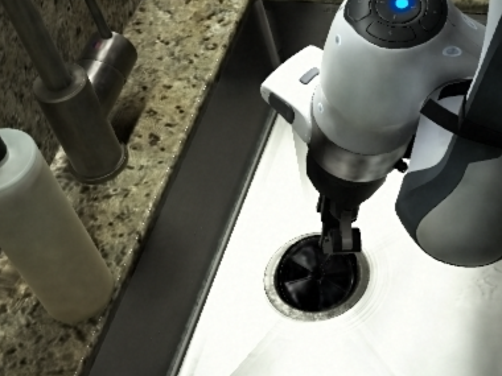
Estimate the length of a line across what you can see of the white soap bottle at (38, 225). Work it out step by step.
Real size: about 6.0 cm
Edge pixels: (1, 247), (72, 206)
Apparent size = sqrt((72 - 1)^2 + (247 - 206)^2) = 82 px
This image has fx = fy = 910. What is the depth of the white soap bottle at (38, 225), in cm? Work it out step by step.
Depth = focal length * real size / apparent size = 910 * 6.0 / 82 = 66.6 cm
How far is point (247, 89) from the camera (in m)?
1.019
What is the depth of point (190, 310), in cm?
92.5
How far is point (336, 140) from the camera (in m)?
0.710
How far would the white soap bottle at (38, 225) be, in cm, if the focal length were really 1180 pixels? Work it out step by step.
Depth = focal length * real size / apparent size = 1180 * 6.0 / 82 = 86.3 cm
